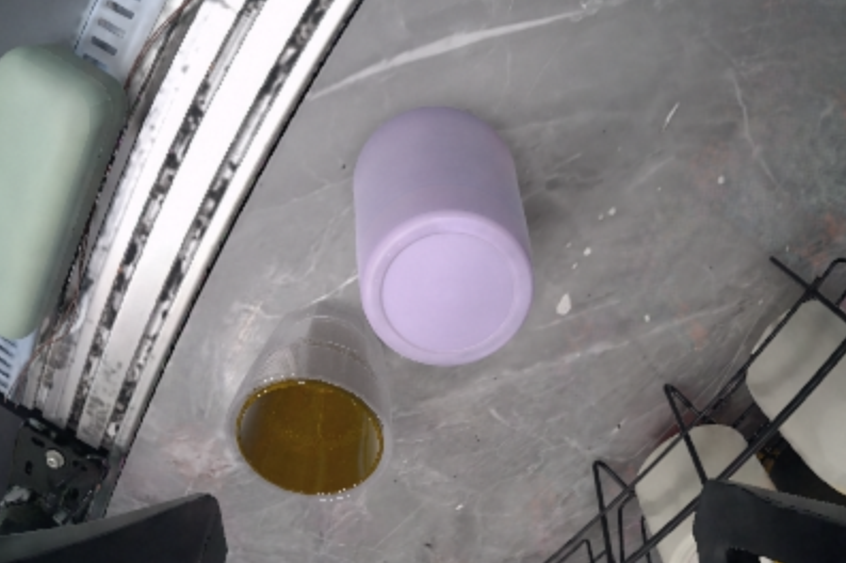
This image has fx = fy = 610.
Q1. Report the horizontal and vertical correction that brings the gripper in line with the green glasses case seen at x=20, y=210.
1: 219 mm left; 48 mm down
2: 219 mm right; 48 mm up
3: 219 mm right; 48 mm down
4: 219 mm left; 48 mm up
A1. 4

Q2. Report the horizontal and vertical correction that brings the gripper in line with the point at x=342, y=227.
1: 58 mm right; 29 mm down
2: 58 mm left; 29 mm up
3: 58 mm right; 29 mm up
4: 58 mm left; 29 mm down
A2. 2

Q3. Report the horizontal and vertical correction that brings the gripper in line with the purple cup seen at x=425, y=182.
1: 9 mm left; 58 mm up
2: 9 mm left; 58 mm down
A3. 1

Q4. Report the horizontal and vertical correction that brings the gripper in line with the point at x=719, y=24.
1: 150 mm left; 145 mm down
2: 150 mm right; 145 mm down
3: 150 mm right; 145 mm up
4: 150 mm left; 145 mm up
A4. 3

Q5. sideways offset the brown glass cup seen at x=297, y=440 vs gripper
1: 83 mm right
2: 83 mm left
A5. 2

Q6. What is the remaining forward travel for the fingers to reach the purple cup seen at x=425, y=182?
1: 80 mm
2: 204 mm
3: 128 mm
A6. 3

